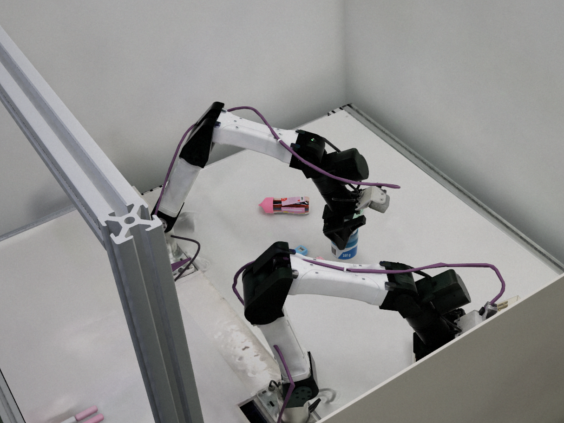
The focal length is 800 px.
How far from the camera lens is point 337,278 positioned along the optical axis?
139.6 cm

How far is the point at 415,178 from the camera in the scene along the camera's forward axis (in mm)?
2272

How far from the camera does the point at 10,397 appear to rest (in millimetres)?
1793

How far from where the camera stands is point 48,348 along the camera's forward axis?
1.88m

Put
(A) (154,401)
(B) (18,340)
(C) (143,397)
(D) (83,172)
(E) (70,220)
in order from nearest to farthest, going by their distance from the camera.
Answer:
(D) (83,172) → (A) (154,401) → (C) (143,397) → (B) (18,340) → (E) (70,220)

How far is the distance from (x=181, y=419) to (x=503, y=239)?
56.60 inches

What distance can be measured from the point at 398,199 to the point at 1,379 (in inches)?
43.73

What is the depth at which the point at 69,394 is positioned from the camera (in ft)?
5.85

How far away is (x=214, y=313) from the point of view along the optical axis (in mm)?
1936

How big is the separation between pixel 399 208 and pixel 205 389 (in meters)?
0.75

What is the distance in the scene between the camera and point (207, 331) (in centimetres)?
189.4

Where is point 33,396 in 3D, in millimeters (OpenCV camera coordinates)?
(-550, 411, 1784)

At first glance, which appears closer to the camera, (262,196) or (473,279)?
(473,279)

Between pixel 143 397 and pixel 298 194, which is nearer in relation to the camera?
pixel 143 397

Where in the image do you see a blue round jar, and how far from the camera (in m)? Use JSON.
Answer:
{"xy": [344, 255], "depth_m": 1.910}

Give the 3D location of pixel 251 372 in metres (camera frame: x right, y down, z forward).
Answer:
(-0.069, 0.360, 1.800)

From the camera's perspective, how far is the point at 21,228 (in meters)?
2.22

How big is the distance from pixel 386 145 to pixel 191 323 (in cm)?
84.8
